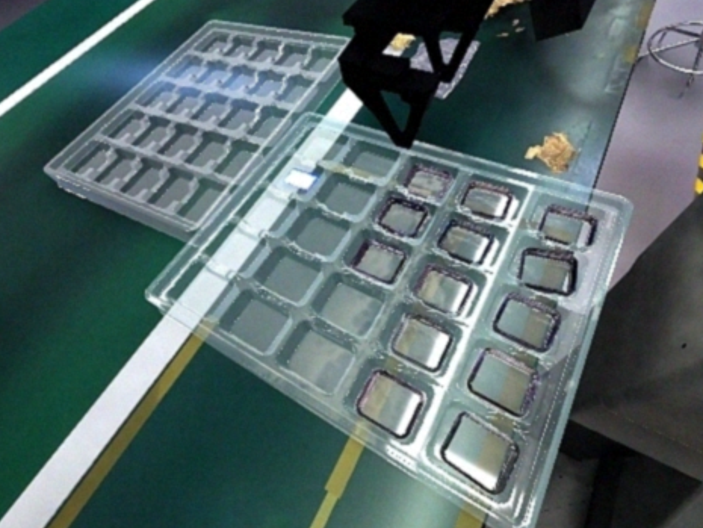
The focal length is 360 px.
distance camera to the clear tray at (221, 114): 552mm.
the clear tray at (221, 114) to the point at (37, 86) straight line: 437mm.
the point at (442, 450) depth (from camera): 267mm.
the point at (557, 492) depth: 666mm.
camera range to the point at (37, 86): 701mm.
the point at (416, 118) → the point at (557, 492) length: 765mm.
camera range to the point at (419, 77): 229mm.
